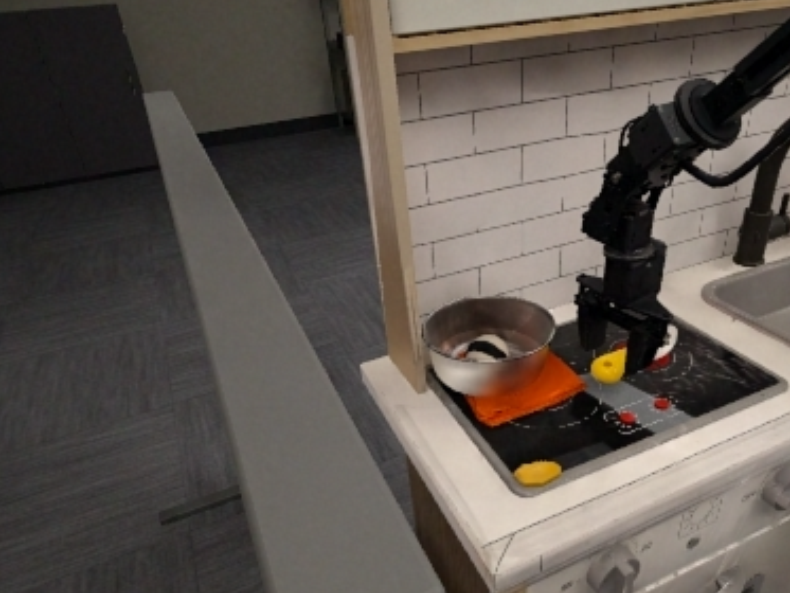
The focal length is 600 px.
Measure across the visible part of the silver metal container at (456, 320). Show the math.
Actual span ≈ 10.1 cm
Opposite edges: (427, 346), (548, 346)
Span in pixels = 548 - 427 = 121 px
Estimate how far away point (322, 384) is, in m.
0.243
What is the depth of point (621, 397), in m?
0.530
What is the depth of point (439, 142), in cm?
53.1
